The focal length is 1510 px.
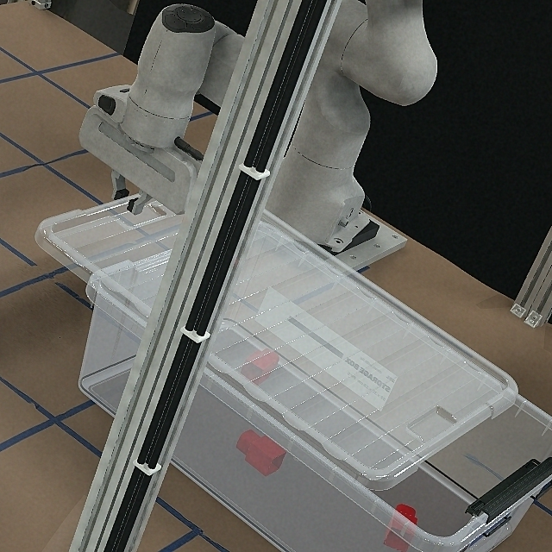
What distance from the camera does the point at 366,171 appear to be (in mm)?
3233

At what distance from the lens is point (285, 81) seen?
1.291m

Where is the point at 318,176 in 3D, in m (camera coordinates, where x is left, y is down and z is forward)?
(-0.069, -0.160, 2.425)

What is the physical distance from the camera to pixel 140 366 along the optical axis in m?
1.485

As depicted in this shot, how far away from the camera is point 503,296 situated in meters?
2.627

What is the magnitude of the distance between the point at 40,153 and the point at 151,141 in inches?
22.54

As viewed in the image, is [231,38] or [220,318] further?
[231,38]

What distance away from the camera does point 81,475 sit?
1862mm

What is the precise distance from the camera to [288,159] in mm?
2452

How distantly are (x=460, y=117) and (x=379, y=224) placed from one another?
50.4 centimetres

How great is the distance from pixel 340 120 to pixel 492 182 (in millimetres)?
775

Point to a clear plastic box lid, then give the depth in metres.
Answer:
(356, 358), 1.956 metres

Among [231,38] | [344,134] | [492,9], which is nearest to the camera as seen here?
[231,38]

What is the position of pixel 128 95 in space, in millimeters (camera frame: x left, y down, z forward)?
(196, -240, 2006)

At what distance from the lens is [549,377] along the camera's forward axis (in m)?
2.444

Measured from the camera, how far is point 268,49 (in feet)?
4.279

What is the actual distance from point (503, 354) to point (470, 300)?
153mm

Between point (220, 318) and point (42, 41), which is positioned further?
point (42, 41)
